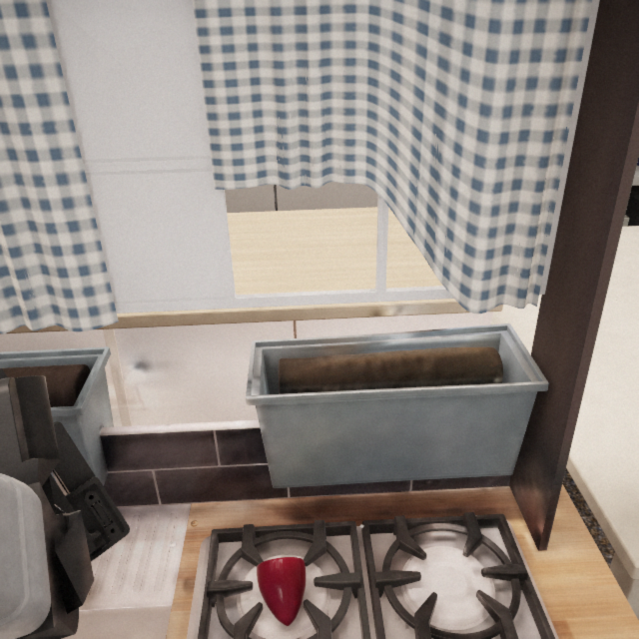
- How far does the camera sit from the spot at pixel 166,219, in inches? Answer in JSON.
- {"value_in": 17.7}
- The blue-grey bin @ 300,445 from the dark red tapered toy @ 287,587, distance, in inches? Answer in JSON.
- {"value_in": 4.6}
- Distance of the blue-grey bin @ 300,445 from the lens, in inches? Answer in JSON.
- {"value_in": 20.6}
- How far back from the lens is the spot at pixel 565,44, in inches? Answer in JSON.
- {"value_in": 15.5}
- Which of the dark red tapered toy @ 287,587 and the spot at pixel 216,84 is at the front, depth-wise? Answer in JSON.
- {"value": "spot at pixel 216,84"}
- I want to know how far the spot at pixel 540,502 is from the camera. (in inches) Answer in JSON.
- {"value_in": 20.8}
